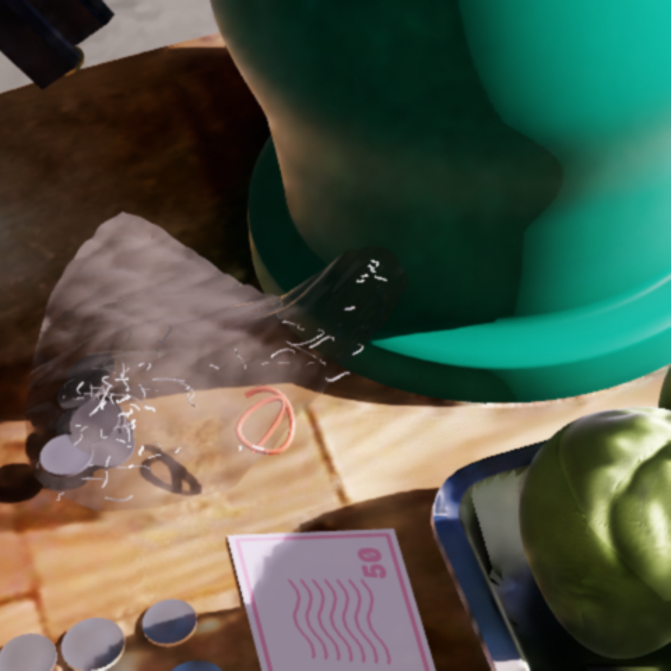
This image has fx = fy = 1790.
Operator: Would you mind estimating how wide the coin at (161, 631) is?
Robot: roughly 2.2cm
Operator: depth of the clear plastic bag
Robot: roughly 80.6cm
Operator: Depth of the silver coin at (90, 650) from the viewer?
Robot: roughly 73.8cm
